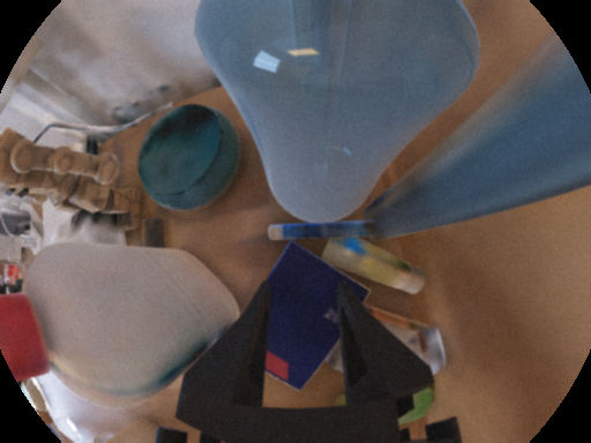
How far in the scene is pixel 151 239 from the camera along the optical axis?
17.0cm

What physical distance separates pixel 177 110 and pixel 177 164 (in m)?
0.053

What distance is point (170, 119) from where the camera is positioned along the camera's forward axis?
14.9 cm

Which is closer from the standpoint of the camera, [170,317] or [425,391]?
[170,317]

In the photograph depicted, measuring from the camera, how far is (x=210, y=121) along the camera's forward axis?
14.6 cm

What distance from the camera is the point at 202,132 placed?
14.5cm

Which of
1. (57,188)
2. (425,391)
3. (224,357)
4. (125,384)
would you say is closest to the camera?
(125,384)

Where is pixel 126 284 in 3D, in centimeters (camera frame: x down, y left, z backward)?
(2.6, 7.0, -7.1)

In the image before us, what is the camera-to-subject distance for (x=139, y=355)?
0.051m

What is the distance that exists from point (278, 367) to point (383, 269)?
9.9cm

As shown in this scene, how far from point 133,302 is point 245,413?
5.8cm

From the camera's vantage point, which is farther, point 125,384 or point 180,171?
point 180,171

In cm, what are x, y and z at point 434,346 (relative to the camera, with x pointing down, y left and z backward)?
(8.9, -9.9, -11.8)

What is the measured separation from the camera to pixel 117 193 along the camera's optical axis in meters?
0.146

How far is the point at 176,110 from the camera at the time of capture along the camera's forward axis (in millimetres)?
150

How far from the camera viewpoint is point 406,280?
0.137m

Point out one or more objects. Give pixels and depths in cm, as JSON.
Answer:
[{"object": "dark teal round bowl", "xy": [222, 184], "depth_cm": 15.7}, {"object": "yellow small tube", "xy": [378, 267], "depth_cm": 13.9}, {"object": "thin blue stick", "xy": [275, 231], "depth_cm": 15.1}]

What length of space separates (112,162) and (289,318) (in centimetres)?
15.7
